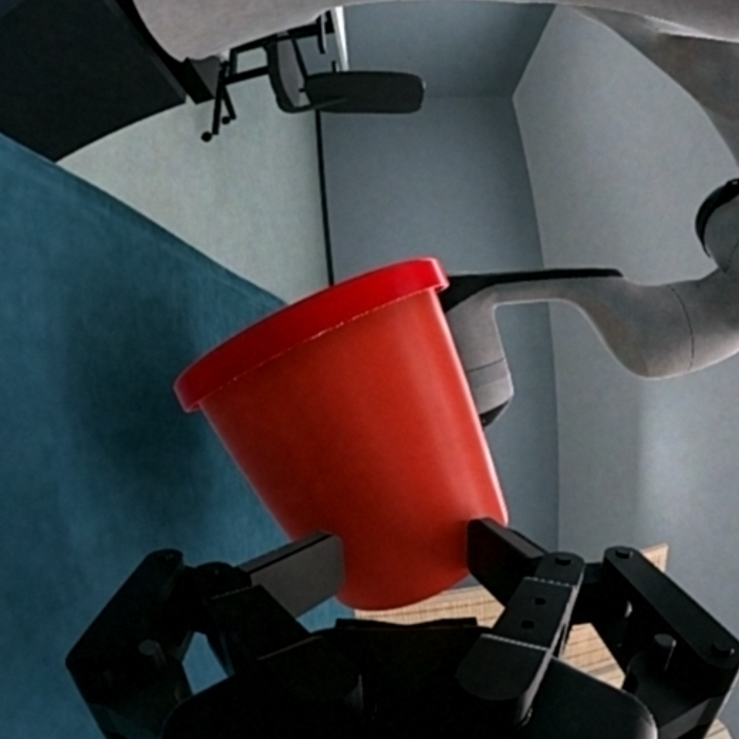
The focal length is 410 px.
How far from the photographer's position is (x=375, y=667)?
0.199ft

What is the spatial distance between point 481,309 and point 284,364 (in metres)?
0.35

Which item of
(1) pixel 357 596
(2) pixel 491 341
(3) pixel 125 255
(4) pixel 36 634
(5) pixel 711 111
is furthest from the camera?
(2) pixel 491 341

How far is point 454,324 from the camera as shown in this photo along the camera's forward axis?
428mm

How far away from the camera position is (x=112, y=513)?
0.14 metres

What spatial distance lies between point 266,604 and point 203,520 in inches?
6.54

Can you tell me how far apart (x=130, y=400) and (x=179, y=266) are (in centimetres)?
9.6

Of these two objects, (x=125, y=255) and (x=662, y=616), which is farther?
(x=125, y=255)

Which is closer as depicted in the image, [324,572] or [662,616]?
[662,616]

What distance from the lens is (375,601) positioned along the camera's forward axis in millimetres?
136

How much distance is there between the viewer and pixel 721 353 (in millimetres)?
344

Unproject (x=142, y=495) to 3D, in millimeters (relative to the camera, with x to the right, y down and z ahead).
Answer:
(-106, 54, 164)

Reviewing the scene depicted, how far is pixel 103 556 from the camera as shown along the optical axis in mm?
127

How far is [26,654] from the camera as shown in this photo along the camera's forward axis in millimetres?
73

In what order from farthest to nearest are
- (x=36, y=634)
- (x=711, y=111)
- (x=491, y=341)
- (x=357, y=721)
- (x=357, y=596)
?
(x=491, y=341) > (x=711, y=111) > (x=357, y=596) > (x=36, y=634) > (x=357, y=721)

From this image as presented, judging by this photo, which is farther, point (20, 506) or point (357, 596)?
point (357, 596)

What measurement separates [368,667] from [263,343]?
0.277 ft

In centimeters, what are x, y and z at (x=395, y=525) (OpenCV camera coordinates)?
(0.8, 5.1, 12.7)

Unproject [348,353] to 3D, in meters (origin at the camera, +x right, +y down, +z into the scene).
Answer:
(-0.006, -0.005, 0.121)

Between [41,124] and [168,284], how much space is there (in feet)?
0.58

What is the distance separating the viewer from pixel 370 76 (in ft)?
4.91

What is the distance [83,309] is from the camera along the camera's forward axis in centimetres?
14.0

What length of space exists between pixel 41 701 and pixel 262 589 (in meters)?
0.10
